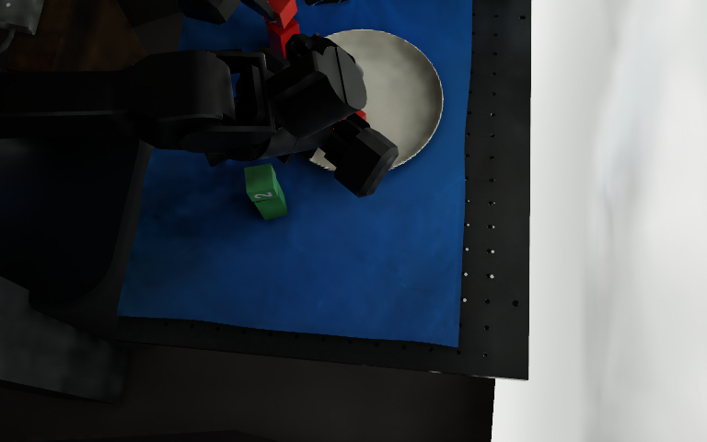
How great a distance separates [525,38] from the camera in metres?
0.83

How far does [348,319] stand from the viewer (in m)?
0.70

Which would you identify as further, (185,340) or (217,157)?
(185,340)

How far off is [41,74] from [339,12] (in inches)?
17.87

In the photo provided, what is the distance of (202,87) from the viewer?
1.626 feet

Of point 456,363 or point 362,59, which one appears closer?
point 456,363

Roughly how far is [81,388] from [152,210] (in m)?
0.64

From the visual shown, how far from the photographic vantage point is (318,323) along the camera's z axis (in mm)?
705

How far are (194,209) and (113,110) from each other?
0.925 ft

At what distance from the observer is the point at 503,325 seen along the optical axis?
27.55 inches

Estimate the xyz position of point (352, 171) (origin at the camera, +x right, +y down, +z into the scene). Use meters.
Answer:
(-0.001, -0.049, 0.636)

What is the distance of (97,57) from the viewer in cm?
133.1

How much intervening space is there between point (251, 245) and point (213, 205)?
69mm

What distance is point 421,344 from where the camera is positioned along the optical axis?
696 mm

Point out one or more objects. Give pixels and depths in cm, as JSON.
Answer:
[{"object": "green cube", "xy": [257, 176], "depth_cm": 67.4}, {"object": "green block", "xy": [272, 208], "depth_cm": 72.1}]

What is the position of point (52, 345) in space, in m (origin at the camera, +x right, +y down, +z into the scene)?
(-0.517, 0.214, 1.108)

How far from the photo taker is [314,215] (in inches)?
29.47

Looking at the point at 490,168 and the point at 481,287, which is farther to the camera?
the point at 490,168
